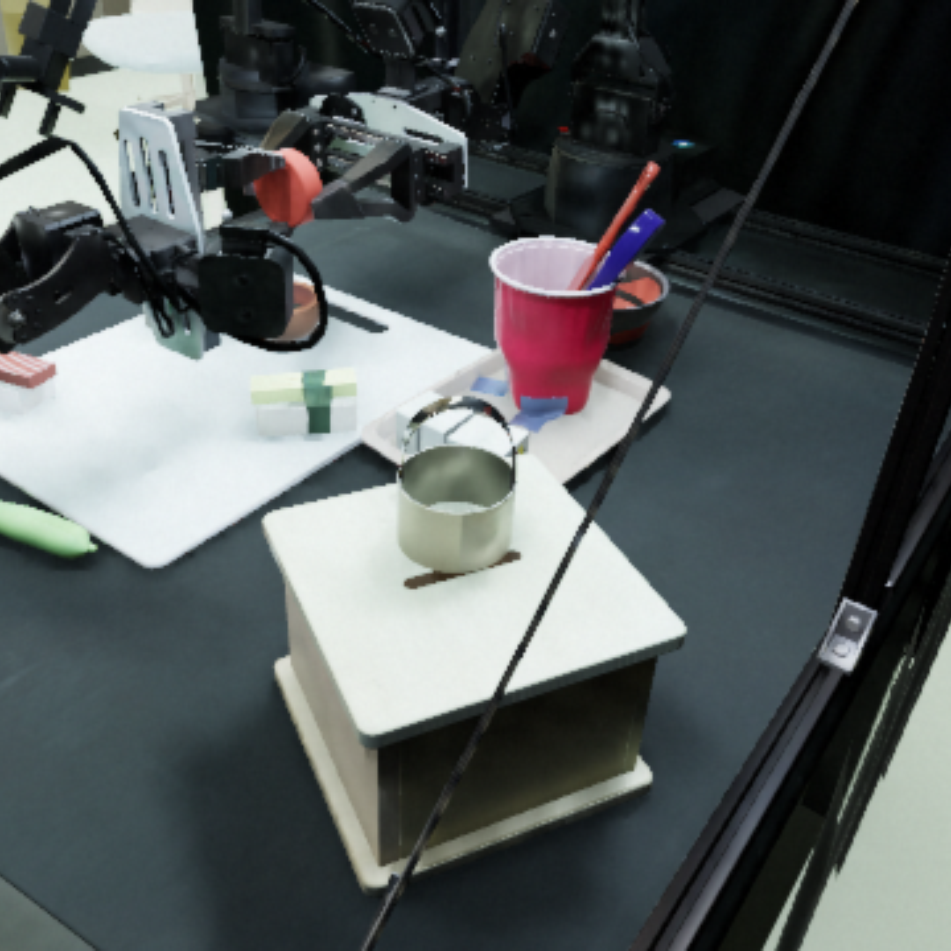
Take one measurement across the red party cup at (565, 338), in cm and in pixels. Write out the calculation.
True size ≈ 8.5 cm
Edge pixels: (494, 320), (604, 348)
Size in the image = √((604 − 494)² + (348 − 320)²) = 114 px
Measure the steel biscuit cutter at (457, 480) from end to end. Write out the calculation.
True size ≈ 8.1 cm
Edge pixels: (457, 396), (457, 573)
Size in the image = 573 − 396 = 177 px
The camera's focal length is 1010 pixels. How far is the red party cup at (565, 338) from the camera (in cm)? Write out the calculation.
Distance from the camera = focal length × true size / size in the image = 1010 × 8.5 / 114 = 75.3 cm
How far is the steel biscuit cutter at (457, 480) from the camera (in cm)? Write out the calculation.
Distance from the camera = focal length × true size / size in the image = 1010 × 8.1 / 177 = 46.2 cm
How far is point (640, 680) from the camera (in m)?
0.457
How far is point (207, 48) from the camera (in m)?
1.600
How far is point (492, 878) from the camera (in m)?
0.456
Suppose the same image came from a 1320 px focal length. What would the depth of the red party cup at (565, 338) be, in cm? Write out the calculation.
Distance from the camera = focal length × true size / size in the image = 1320 × 8.5 / 114 = 98.4 cm
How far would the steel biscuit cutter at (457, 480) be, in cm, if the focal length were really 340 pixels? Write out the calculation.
Distance from the camera = focal length × true size / size in the image = 340 × 8.1 / 177 = 15.6 cm
